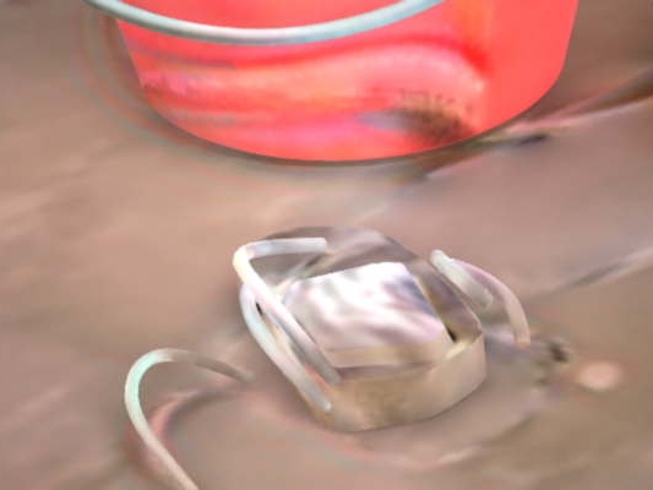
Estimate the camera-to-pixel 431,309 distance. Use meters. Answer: 0.653 m
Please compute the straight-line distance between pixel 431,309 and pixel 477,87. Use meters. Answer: 0.106 m
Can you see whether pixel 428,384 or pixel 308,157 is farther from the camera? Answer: pixel 308,157
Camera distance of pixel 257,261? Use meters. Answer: 0.687 m
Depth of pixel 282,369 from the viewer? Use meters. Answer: 0.646 m
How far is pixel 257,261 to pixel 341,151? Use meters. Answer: 0.069 m
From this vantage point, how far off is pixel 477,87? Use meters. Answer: 0.743 m
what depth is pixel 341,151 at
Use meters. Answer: 0.747 m
